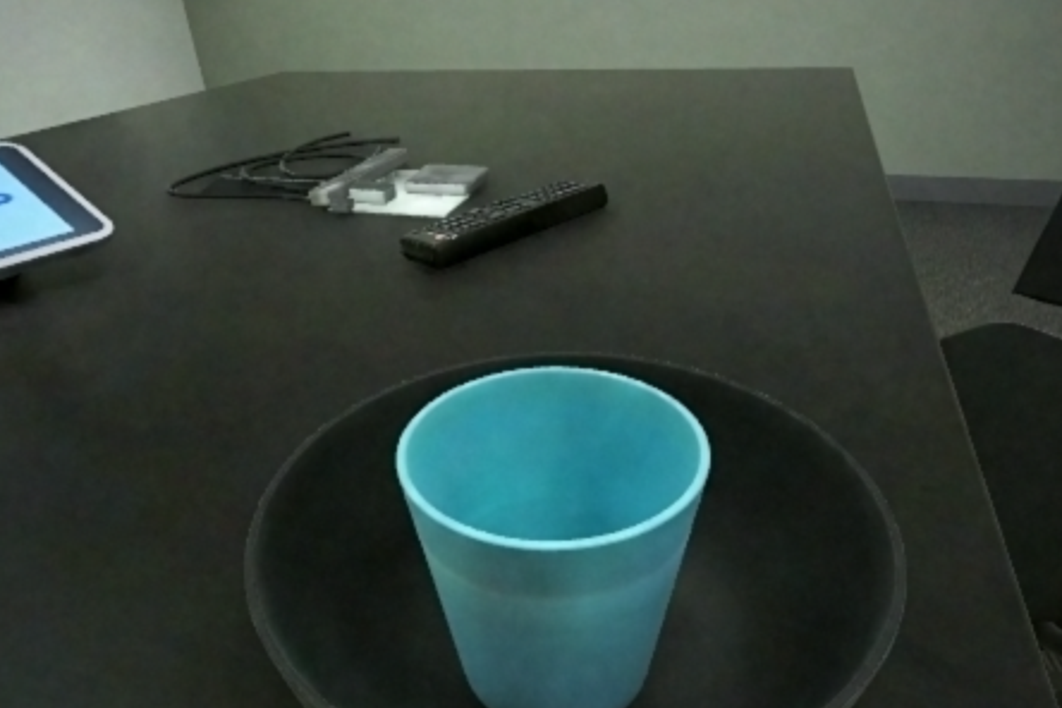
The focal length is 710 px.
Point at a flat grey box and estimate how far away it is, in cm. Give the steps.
Pixel: (446, 182)
Edge pixels: (406, 180), (485, 180)
Size in pixels = 485 - 406 = 79 px
Real size ~ 7.8 cm
Distance from the camera = focal length * real size / size in pixels = 710 * 7.8 / 79 = 70.1 cm
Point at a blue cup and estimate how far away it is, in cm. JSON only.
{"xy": [513, 517], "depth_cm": 23.0}
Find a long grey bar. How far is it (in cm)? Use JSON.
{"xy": [340, 190], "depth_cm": 68.7}
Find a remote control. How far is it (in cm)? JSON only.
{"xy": [582, 194], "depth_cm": 62.0}
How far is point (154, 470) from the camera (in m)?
0.332
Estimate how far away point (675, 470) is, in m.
0.192
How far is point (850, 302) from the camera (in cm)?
45.0
